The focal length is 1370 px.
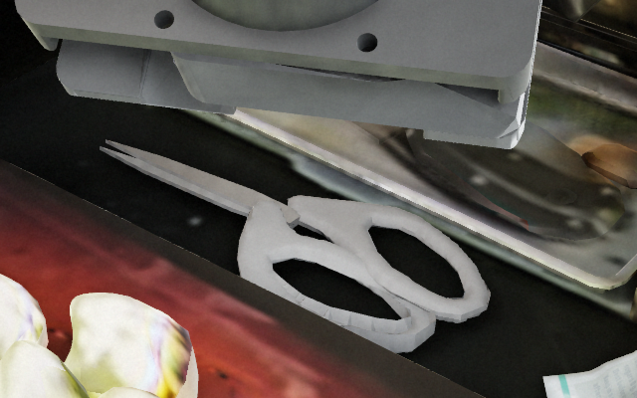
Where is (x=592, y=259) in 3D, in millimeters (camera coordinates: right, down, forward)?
(115, 25, 575)

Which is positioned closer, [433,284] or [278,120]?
[433,284]

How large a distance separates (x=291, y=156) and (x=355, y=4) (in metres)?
0.383

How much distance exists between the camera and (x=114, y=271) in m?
0.539

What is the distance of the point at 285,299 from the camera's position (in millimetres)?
526

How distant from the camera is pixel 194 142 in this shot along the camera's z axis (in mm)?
648

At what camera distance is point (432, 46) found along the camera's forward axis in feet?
0.845

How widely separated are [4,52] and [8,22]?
33mm

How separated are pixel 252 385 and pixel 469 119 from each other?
0.763ft

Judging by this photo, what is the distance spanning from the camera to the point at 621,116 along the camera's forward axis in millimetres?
668

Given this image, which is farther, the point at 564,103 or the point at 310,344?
the point at 564,103

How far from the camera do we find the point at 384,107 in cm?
27.9

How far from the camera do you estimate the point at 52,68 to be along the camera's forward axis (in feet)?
2.307

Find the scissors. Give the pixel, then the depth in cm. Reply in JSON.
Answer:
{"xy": [349, 227], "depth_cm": 57.8}

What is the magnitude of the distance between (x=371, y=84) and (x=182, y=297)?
26.7 centimetres

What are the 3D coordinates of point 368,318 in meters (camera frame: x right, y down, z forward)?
(0.019, 0.047, 0.530)

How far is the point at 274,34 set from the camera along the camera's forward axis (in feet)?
0.859

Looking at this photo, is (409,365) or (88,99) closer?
(409,365)
